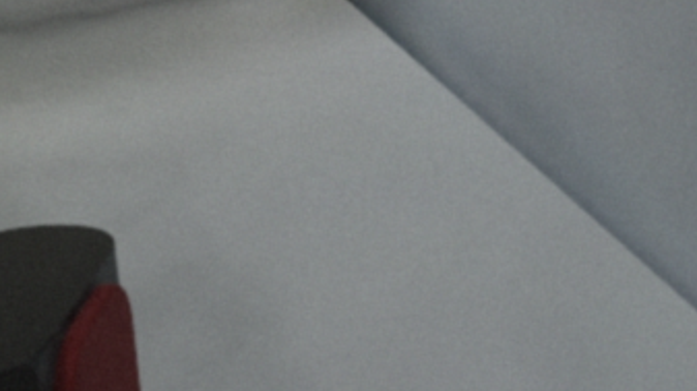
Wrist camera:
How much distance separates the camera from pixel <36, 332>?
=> Around 10 cm.
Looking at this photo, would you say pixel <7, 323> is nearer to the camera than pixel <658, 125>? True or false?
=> True.
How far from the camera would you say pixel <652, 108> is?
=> Around 43 cm.
